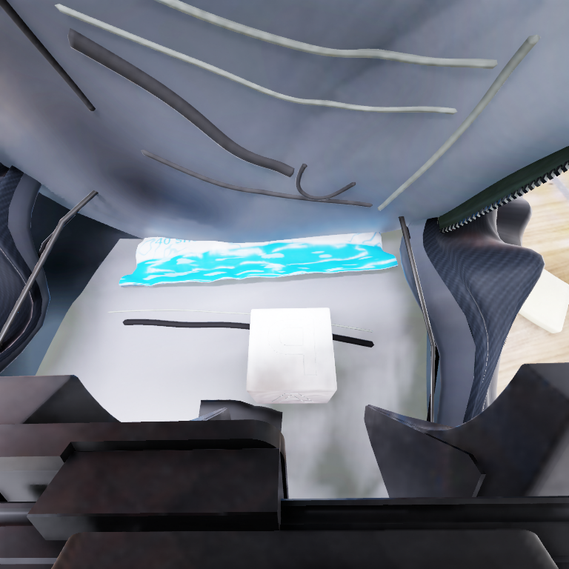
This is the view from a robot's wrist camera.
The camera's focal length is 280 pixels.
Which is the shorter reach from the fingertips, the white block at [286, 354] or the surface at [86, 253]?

Pretty sure it's the white block at [286, 354].

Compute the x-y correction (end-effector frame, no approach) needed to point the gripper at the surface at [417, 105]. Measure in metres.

0.042 metres to the right and 0.145 metres up in the gripper's frame.

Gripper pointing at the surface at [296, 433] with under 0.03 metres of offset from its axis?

no

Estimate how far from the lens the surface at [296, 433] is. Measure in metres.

0.195 metres, roughly.

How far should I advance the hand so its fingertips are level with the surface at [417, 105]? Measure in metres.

Estimated 0.013 metres.

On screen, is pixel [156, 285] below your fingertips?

No.

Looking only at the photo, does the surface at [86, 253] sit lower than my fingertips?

No.

